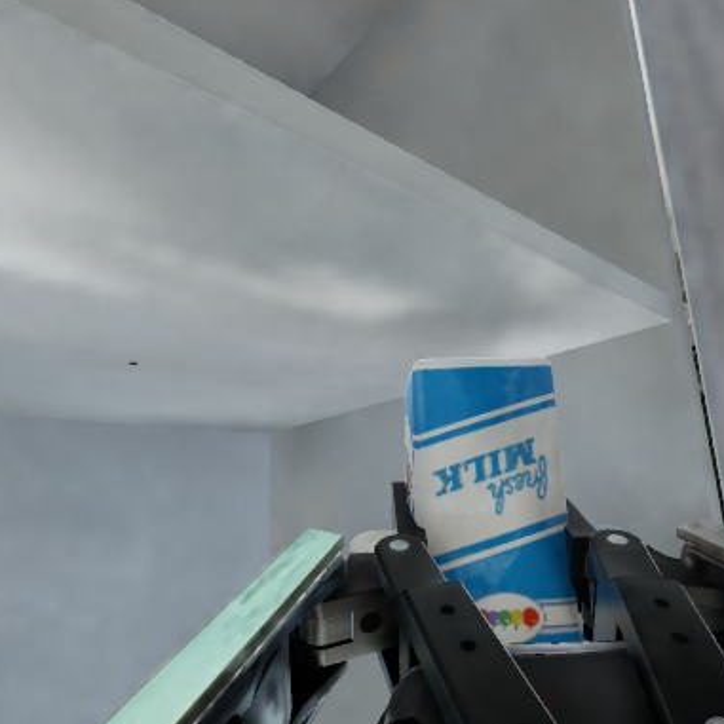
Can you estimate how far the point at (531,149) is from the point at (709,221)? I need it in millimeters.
About 82 millimeters apart.
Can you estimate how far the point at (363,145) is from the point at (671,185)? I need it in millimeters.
About 147 millimeters apart.
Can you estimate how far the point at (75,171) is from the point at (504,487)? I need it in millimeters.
About 112 millimeters apart.
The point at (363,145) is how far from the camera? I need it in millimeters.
Depth: 95 millimeters.
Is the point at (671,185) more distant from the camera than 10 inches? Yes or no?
No
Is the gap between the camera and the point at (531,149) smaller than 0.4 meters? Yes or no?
Yes
